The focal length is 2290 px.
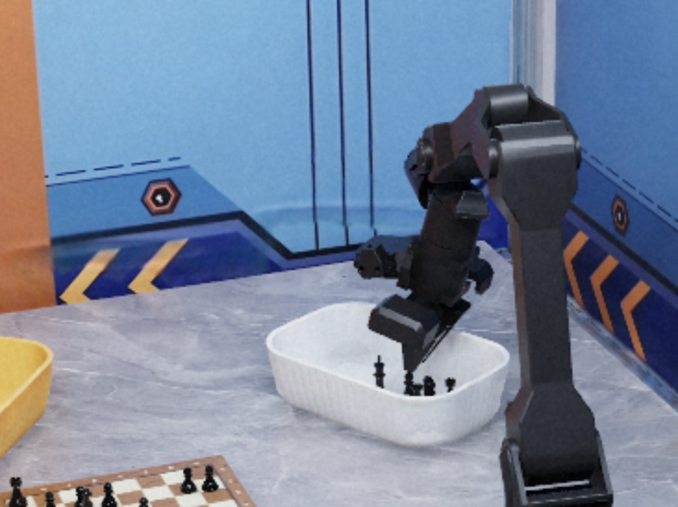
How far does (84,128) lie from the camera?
8.586 feet

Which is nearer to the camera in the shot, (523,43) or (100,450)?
(100,450)

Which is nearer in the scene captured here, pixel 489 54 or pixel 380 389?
pixel 380 389

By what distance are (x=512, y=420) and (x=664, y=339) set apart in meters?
0.556

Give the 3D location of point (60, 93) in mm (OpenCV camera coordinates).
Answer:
(-316, -182, 2593)

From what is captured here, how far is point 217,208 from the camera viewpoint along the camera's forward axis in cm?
270.7

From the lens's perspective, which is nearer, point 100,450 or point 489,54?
point 100,450

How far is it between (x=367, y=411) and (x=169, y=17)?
56.9 cm

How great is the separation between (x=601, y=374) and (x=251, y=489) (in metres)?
0.442

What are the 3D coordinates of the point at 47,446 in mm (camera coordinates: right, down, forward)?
(-296, 196, 2320)

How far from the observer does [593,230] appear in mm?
2682

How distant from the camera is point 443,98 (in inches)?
108.23

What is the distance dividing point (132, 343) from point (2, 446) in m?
0.308

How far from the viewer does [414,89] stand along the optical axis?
273.4 cm

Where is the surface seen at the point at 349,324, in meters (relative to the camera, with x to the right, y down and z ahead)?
(0.011, 0.077, 2.489)

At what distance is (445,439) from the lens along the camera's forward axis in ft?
7.532

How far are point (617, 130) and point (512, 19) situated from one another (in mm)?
233

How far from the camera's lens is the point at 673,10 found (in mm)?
2393

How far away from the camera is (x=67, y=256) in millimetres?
2662

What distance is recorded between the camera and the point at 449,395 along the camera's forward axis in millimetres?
2265

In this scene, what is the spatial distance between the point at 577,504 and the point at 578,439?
58 millimetres
